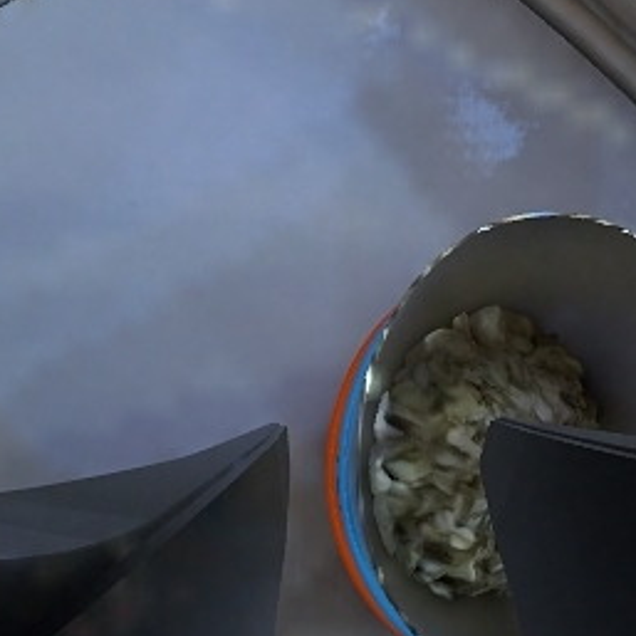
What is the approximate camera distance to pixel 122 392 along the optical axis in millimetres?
182

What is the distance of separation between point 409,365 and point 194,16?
17.3 centimetres

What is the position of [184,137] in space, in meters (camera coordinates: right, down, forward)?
(-0.050, -0.066, 0.212)

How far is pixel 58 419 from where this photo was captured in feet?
0.57

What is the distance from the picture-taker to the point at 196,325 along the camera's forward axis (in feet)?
0.64

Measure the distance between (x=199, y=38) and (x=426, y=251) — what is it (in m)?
0.13

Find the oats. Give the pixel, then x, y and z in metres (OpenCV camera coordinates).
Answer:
[424,382], at (0.030, 0.019, 0.168)

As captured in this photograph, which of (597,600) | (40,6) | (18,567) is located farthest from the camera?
(40,6)

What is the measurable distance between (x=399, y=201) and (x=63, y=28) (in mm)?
158

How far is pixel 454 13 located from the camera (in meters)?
0.26

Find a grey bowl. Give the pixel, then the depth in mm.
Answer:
[624, 340], 174 mm

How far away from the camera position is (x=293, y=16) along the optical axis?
0.789ft

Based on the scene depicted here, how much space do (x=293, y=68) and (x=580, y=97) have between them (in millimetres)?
149

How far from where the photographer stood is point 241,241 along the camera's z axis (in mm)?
206

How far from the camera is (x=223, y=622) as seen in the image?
43 millimetres

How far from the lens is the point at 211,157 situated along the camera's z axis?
212mm

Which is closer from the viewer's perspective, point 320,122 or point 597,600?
point 597,600

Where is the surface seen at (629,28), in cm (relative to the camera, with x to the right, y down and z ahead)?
(17.2, -15.1, 26.5)

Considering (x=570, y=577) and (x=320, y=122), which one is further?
(x=320, y=122)
